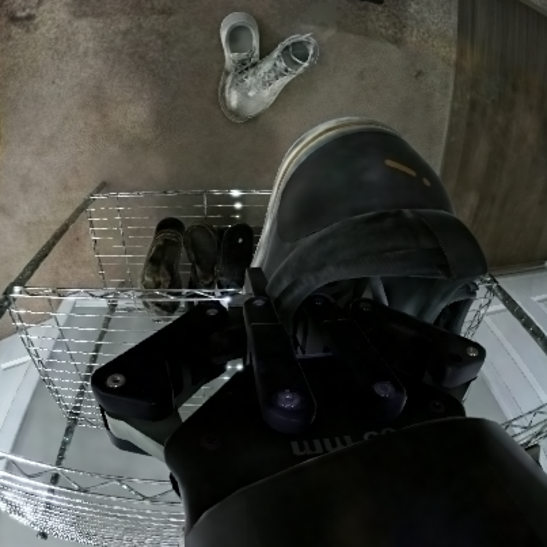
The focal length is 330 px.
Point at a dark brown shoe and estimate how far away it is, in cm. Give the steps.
Location: (206, 254)
Edges: (187, 253), (221, 253)
Span in the image = 221 − 187 = 34 px
True span ≈ 9.2 cm
Distance from the camera = focal length × true span / span in the image = 330 × 9.2 / 34 = 89.3 cm
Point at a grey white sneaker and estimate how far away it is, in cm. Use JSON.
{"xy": [234, 35], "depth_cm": 74.5}
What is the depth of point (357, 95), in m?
0.846
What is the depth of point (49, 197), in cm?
97.0
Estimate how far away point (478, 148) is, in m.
0.921
